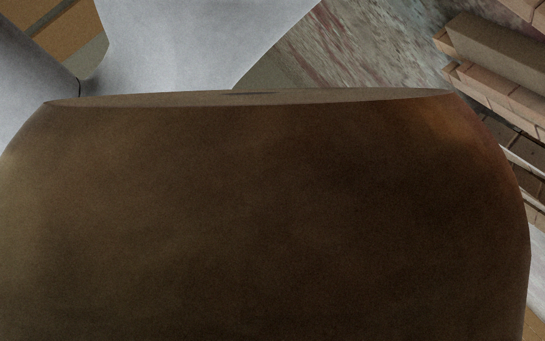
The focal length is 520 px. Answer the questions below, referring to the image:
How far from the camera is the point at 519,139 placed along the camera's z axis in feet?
1.880

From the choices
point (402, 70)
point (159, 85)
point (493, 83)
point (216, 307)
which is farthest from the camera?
point (402, 70)

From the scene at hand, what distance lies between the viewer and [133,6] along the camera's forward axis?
237 mm

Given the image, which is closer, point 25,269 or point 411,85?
point 25,269

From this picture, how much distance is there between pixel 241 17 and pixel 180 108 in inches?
8.67

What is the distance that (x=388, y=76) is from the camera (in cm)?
102.8

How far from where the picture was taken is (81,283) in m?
0.038

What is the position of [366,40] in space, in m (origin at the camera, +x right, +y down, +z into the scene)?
(0.176, -0.241, 0.965)

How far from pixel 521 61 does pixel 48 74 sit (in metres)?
0.388

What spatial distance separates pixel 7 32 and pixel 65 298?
0.257 metres

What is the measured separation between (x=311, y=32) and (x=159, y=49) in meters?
1.205

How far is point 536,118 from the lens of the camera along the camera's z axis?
47.3 centimetres

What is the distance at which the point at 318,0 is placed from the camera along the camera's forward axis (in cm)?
28.2

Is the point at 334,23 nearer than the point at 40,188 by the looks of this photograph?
No

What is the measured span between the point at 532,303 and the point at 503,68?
135.9 cm

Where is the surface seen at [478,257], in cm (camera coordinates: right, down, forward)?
(1.7, 0.7, 4.2)

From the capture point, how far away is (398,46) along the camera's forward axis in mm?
821

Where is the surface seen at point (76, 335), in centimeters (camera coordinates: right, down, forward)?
(-1.4, 1.2, 3.8)

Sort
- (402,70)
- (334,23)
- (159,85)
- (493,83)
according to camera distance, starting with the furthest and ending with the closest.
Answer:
(334,23) → (402,70) → (493,83) → (159,85)

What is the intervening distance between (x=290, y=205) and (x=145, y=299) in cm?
1.2

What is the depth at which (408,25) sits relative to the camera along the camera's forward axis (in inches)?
28.17

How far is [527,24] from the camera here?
457 mm

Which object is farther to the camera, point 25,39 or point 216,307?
point 25,39
